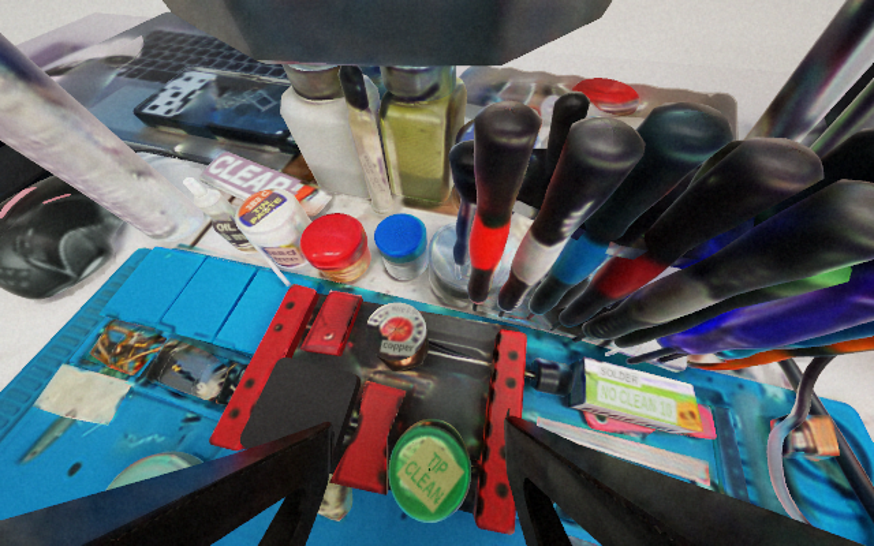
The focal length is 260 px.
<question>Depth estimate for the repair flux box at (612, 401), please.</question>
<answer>About 119mm</answer>
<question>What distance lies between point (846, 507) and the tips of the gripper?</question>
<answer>About 192mm</answer>
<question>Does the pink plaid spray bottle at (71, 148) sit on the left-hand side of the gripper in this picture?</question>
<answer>Yep</answer>
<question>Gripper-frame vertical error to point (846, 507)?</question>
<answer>49mm down</answer>
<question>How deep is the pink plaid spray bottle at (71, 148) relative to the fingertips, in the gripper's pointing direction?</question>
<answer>About 54mm</answer>
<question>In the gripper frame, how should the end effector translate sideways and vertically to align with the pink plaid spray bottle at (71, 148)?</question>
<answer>182mm to the left; 116mm up</answer>
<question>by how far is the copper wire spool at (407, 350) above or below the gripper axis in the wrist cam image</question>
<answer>20mm up</answer>
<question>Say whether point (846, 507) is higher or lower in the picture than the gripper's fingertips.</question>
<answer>Lower</answer>
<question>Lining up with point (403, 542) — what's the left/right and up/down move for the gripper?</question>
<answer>9mm to the left; 63mm down</answer>
